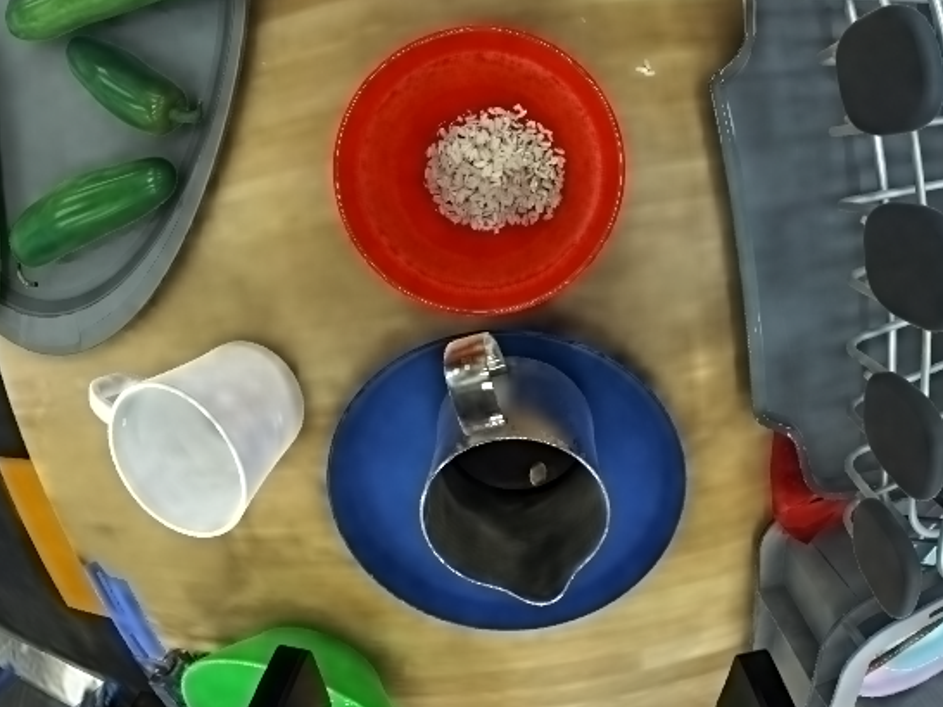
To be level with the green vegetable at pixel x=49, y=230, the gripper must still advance 4.8 inches.
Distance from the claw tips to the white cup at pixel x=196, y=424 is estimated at 8.9 inches.
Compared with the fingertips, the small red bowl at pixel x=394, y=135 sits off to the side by 2.2 inches left.
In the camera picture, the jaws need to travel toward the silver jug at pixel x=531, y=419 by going up.
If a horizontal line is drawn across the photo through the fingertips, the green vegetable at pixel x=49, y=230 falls above it.
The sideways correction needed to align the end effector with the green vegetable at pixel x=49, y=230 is 9.9 inches left.
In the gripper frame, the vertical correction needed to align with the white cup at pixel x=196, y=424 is 0.9 inches down.
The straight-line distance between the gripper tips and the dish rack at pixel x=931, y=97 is 6.7 inches.
